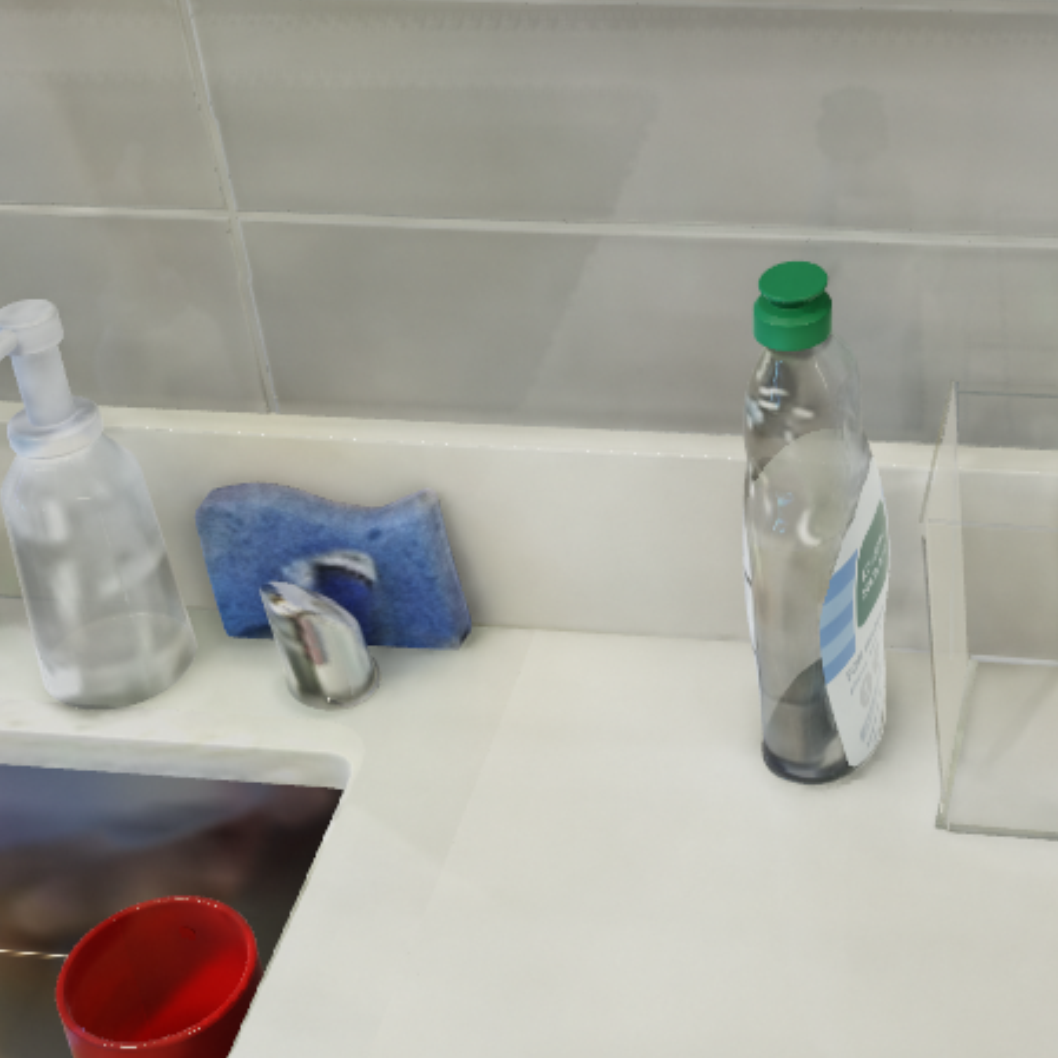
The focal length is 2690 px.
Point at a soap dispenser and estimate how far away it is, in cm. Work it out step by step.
Position in the image: (83, 639)
Endpoints: (20, 302), (131, 705)
Apparent size = sqrt((131 - 20)^2 + (705 - 302)^2) = 418 px
Real size: about 19.0 cm
Depth = focal length * real size / apparent size = 2690 * 19.0 / 418 = 122.3 cm
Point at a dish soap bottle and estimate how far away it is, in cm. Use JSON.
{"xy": [821, 606], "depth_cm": 106.6}
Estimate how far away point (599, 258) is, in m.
1.118
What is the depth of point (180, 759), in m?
1.187
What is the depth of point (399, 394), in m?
1.177
